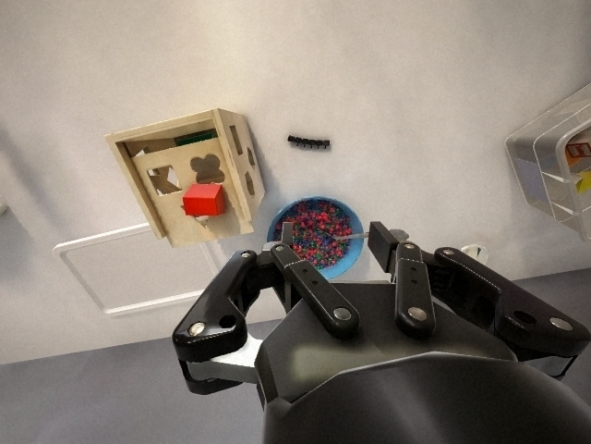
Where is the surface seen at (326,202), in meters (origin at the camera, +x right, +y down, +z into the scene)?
(0.055, -0.035, 0.388)

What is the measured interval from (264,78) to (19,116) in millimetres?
421

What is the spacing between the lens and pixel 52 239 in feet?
1.521

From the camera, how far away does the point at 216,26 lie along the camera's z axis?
326 mm

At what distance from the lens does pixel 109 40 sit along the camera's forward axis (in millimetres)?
332

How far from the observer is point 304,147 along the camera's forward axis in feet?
1.297

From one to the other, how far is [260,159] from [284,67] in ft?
0.487

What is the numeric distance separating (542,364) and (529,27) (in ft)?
1.655

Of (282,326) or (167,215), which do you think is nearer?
(282,326)

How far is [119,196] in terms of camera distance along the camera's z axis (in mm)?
428

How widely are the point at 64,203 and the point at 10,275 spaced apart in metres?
0.258

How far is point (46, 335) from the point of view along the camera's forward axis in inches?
22.63

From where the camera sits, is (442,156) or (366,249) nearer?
(442,156)

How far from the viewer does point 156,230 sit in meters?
0.302

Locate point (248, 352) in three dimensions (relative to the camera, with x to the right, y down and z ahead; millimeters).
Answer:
(-16, 45, 75)

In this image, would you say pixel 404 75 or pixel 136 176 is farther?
pixel 404 75

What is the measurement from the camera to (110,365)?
1.758 ft
